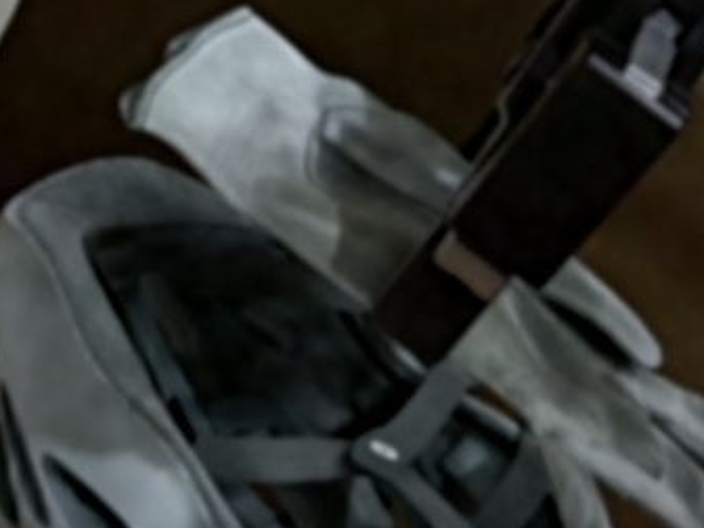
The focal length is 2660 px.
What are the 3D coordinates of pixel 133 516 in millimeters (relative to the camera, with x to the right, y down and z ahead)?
(-66, 76, 801)

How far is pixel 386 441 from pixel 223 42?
11.24 inches

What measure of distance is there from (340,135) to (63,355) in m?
0.178

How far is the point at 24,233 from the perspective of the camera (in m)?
0.850

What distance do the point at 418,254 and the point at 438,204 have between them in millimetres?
42

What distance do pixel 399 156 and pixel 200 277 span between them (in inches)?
10.39

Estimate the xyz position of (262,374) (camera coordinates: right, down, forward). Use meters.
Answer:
(-0.032, 0.040, 0.970)

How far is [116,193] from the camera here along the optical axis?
0.915 metres

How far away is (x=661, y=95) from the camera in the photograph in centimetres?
57.5

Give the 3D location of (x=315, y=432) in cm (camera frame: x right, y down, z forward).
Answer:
(-1.3, 6.2, 98.0)

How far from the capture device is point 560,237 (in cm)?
59.5

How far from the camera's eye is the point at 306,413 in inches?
38.58

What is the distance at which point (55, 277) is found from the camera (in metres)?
0.830

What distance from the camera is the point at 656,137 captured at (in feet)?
1.885

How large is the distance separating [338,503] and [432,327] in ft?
1.124

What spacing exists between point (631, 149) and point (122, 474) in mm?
274

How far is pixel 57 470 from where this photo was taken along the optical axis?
0.816 metres

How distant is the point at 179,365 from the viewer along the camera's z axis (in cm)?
96.5
